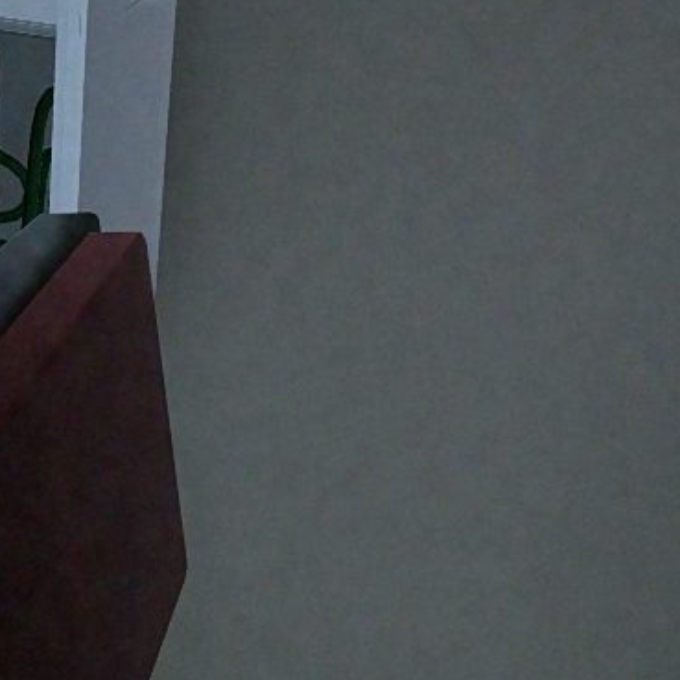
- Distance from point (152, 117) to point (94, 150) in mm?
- Approximately 22 mm
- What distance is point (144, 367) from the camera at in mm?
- Approximately 73 mm
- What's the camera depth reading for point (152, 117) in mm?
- Approximately 111 mm
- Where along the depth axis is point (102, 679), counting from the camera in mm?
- Approximately 64 mm
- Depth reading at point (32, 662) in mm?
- Approximately 55 mm
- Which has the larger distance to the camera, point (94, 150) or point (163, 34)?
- Point (163, 34)
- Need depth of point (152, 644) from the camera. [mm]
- Approximately 74 mm
